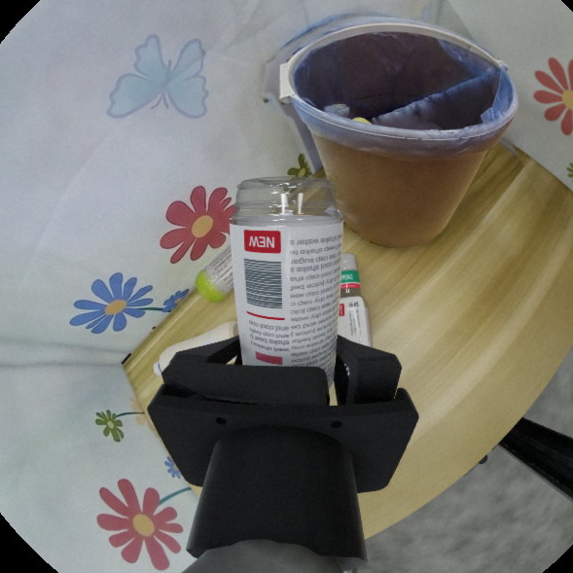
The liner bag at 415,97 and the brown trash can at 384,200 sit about 22.3 cm from each other.
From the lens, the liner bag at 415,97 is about 30.3 cm away.
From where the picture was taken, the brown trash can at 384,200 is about 27.2 cm away.
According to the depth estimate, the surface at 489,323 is 33.0 cm from the camera.
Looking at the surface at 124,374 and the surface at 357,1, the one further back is the surface at 124,374.
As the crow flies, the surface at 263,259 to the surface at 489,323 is 40.3 cm.
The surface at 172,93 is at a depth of 21.5 cm.
